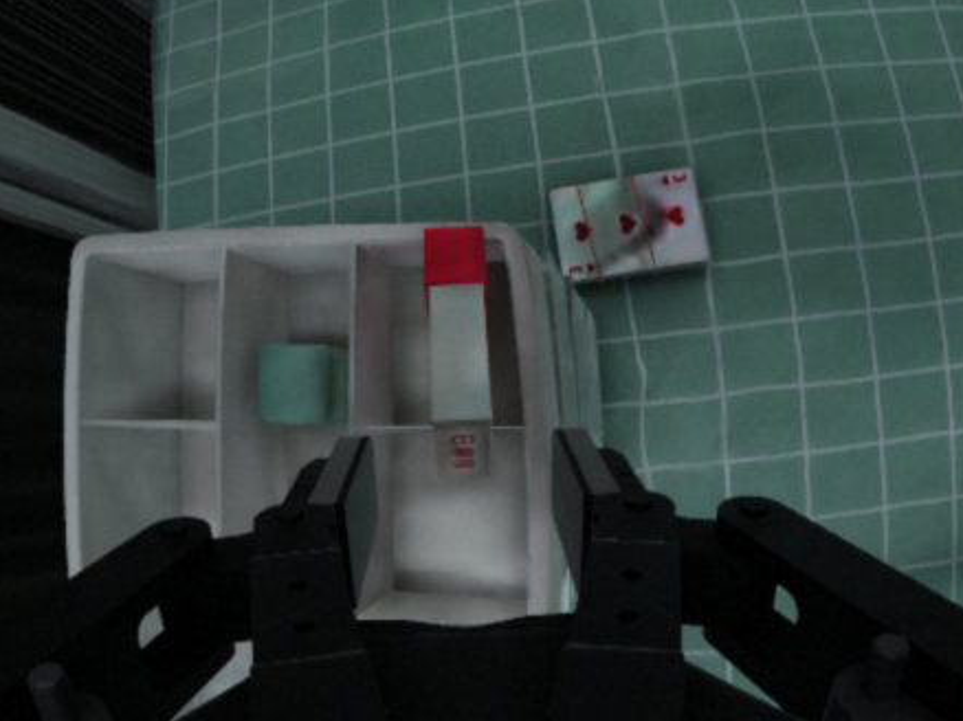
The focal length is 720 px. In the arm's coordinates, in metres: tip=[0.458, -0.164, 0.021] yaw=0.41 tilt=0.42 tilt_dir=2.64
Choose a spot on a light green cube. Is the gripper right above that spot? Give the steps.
Light green cube: at (291, 370)
Going straight down, the gripper lands at: (529, 457)
Gap right in the image ≈ -0.072 m
Gap up in the image ≈ 0.030 m
Image right, in the arm's axes = (cos(yaw), sin(yaw)) = (cos(0.41), sin(0.41)) = (0.917, 0.399)
Image up, in the arm's axes = (-sin(yaw), cos(yaw)) = (-0.399, 0.917)
Move = gap right × image right + gap up × image up = -0.072 × (0.917, 0.399) + 0.030 × (-0.399, 0.917) = (-0.078, -0.001) m
Goal = tip + move = (0.458, -0.164) + (-0.078, -0.001) = (0.380, -0.165) m
Distance to move = √((-0.078)² + (-0.001)²) = 0.078 m
Lined up (within 0.02 m)? 0.078 ≥ 0.02, so no
